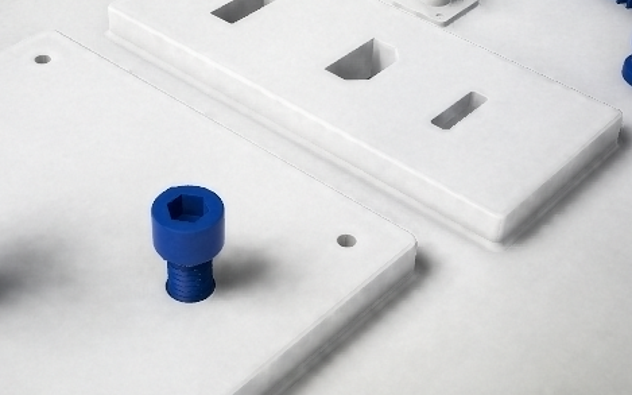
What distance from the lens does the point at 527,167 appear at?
23.9 centimetres

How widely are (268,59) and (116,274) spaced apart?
0.254 ft

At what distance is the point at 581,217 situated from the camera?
24.0 cm

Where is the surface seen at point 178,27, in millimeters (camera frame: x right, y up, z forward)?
(-33, 41, 275)

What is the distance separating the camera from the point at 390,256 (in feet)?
0.709

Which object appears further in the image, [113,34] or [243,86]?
[113,34]

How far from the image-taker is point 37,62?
0.264 metres

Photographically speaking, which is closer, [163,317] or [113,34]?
[163,317]

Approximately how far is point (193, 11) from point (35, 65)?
0.140 ft

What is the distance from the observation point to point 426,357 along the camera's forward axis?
0.208m

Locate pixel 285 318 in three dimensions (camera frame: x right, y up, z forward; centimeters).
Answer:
(-0.5, -2.2, 20.3)

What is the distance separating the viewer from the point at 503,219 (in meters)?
0.227

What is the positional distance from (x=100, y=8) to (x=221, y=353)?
0.132 metres

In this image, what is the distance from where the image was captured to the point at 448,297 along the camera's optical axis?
0.723ft

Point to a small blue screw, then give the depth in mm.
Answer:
(187, 232), 191 mm

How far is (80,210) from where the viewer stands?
8.75 inches

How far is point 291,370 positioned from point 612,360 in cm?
5.9
